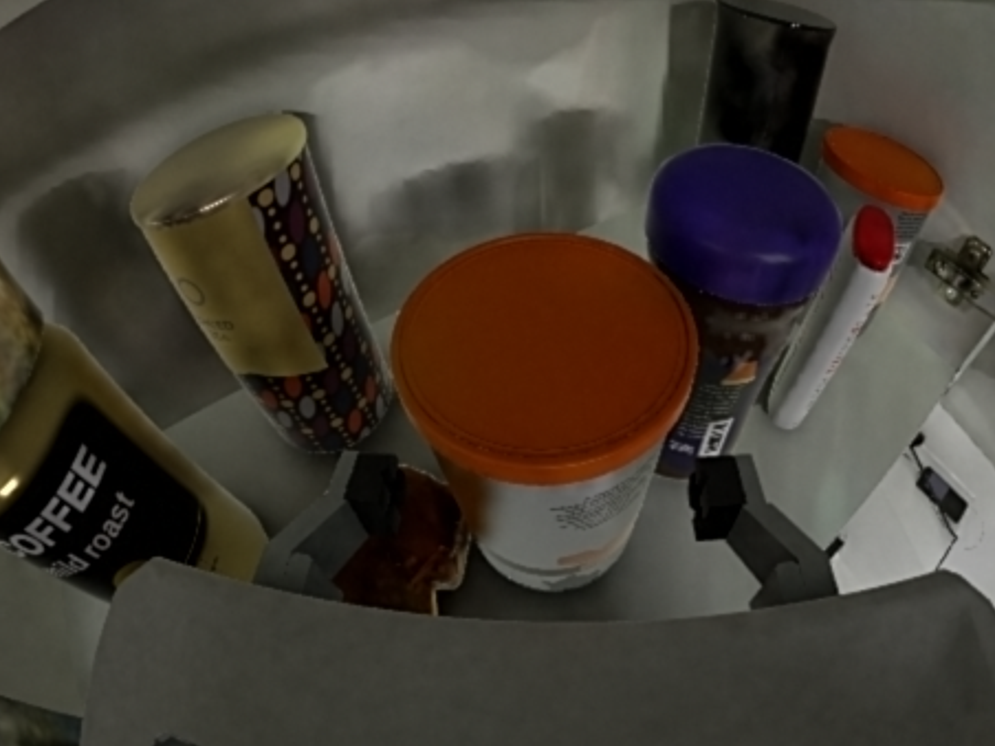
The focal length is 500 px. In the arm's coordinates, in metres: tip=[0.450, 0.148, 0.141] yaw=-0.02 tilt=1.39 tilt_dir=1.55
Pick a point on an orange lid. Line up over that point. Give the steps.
Orange lid: at (525, 364)
Where the gripper would land: (552, 562)
Gap right in the picture ~ -0.003 m
Gap up in the picture ~ 0.012 m
Picture right, in the arm's axes = (cos(yaw), sin(yaw)) = (cos(-0.02), sin(-0.02)) = (1.000, -0.020)
Picture up, in the arm's axes = (-sin(yaw), cos(yaw)) = (0.020, 1.000)
Move = gap right * picture right + gap up * picture up = -0.003 * (1.000, -0.020) + 0.012 * (0.020, 1.000) = (-0.003, 0.012) m
Target = tip + move = (0.450, 0.148) + (-0.003, 0.012) = (0.447, 0.160) m
Distance to move = sqrt((-0.003)**2 + 0.012**2) = 0.012 m
Lined up to begin with (within 0.02 m)? 0.012 < 0.02, so yes
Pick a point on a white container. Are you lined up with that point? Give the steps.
White container: at (824, 342)
Where the gripper would land: (552, 562)
Gap right in the picture ~ 0.119 m
Gap up in the picture ~ 0.070 m
Picture right, in the arm's axes = (cos(yaw), sin(yaw)) = (cos(-0.02), sin(-0.02)) = (1.000, -0.020)
Picture up, in the arm's axes = (-sin(yaw), cos(yaw)) = (0.020, 1.000)
Move = gap right * picture right + gap up * picture up = 0.119 * (1.000, -0.020) + 0.070 * (0.020, 1.000) = (0.120, 0.068) m
Target = tip + move = (0.450, 0.148) + (0.120, 0.068) = (0.570, 0.216) m
Distance to move = sqrt(0.120**2 + 0.068**2) = 0.138 m
Lined up (within 0.02 m)? 0.138 >= 0.02, so no
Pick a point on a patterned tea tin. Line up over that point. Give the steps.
Patterned tea tin: at (302, 293)
Where the gripper would land: (552, 562)
Gap right in the picture ~ -0.095 m
Gap up in the picture ~ 0.066 m
Picture right, in the arm's axes = (cos(yaw), sin(yaw)) = (cos(-0.02), sin(-0.02)) = (1.000, -0.020)
Picture up, in the arm's axes = (-sin(yaw), cos(yaw)) = (0.020, 1.000)
Move = gap right * picture right + gap up * picture up = -0.095 * (1.000, -0.020) + 0.066 * (0.020, 1.000) = (-0.094, 0.068) m
Target = tip + move = (0.450, 0.148) + (-0.094, 0.068) = (0.356, 0.216) m
Distance to move = sqrt((-0.094)**2 + 0.068**2) = 0.116 m
Lined up to begin with (within 0.02 m)? 0.116 >= 0.02, so no
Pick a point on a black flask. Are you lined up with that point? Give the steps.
Black flask: at (749, 104)
Where the gripper would land: (552, 562)
Gap right in the picture ~ 0.103 m
Gap up in the picture ~ 0.193 m
Picture right, in the arm's axes = (cos(yaw), sin(yaw)) = (cos(-0.02), sin(-0.02)) = (1.000, -0.020)
Picture up, in the arm's axes = (-sin(yaw), cos(yaw)) = (0.020, 1.000)
Move = gap right * picture right + gap up * picture up = 0.103 * (1.000, -0.020) + 0.193 * (0.020, 1.000) = (0.107, 0.191) m
Target = tip + move = (0.450, 0.148) + (0.107, 0.191) = (0.557, 0.339) m
Distance to move = sqrt(0.107**2 + 0.191**2) = 0.219 m
Lined up (within 0.02 m)? 0.219 >= 0.02, so no
